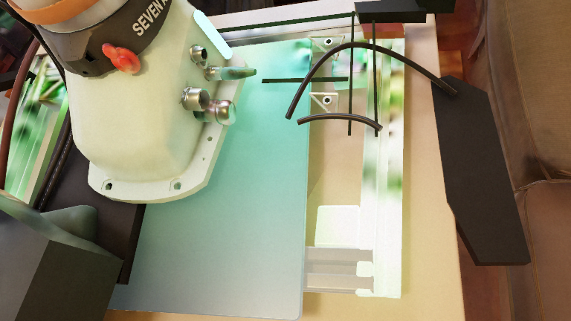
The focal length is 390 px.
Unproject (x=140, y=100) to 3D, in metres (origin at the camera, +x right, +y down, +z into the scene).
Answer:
(-0.126, -0.052, 0.340)

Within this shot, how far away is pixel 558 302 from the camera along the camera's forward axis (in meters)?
0.559

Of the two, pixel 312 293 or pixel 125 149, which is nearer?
pixel 125 149

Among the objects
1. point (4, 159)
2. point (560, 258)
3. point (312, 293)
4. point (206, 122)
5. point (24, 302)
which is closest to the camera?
point (24, 302)

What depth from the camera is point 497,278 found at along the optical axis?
3.217 feet

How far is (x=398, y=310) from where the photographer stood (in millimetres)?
352

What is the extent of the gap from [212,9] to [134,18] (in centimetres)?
80.4

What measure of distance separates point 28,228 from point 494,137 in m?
0.422

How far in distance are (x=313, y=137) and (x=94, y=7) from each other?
247 mm

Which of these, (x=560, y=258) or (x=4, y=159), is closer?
(x=4, y=159)

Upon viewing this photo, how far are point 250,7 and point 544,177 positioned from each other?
0.801 m

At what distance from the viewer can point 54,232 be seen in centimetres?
33.0

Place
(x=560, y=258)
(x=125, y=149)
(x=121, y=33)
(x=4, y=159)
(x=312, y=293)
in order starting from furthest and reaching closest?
1. (x=560, y=258)
2. (x=4, y=159)
3. (x=312, y=293)
4. (x=125, y=149)
5. (x=121, y=33)

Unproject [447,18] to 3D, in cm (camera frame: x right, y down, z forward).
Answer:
(55.0, -48.2, 132.3)

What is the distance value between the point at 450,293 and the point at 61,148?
423 millimetres

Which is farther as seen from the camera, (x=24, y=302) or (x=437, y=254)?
(x=437, y=254)

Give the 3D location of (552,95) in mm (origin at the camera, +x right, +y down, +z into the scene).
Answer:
(468, -114, 685)

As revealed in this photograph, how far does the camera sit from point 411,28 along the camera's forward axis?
46.9 centimetres

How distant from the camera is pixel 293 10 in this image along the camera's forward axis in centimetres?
53.0

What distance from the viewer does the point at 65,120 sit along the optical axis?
470mm

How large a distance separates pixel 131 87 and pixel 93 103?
0.131 feet

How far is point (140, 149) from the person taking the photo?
35.1 centimetres

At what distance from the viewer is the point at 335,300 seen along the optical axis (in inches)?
14.50
